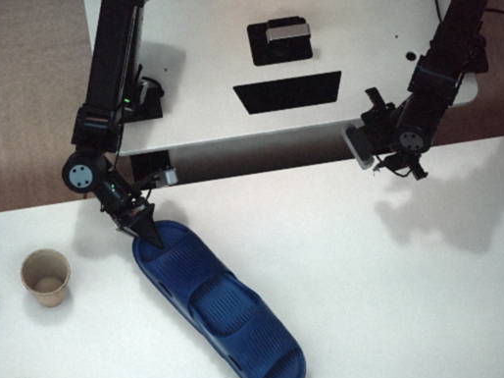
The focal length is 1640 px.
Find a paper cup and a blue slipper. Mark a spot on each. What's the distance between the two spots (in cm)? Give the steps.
Paper cup: at (48, 271), depth ≈ 279.2 cm
Blue slipper: at (189, 257), depth ≈ 269.5 cm
Offset in the image plane ≈ 24.5 cm
Depth offset = 279.2 − 269.5 = 9.7 cm
Distance = √(offset in the image plane² + depth offset²) = √(24.5² + 9.7²) = 26.4 cm
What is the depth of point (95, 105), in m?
2.66
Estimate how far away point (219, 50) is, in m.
3.00
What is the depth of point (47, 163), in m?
3.73
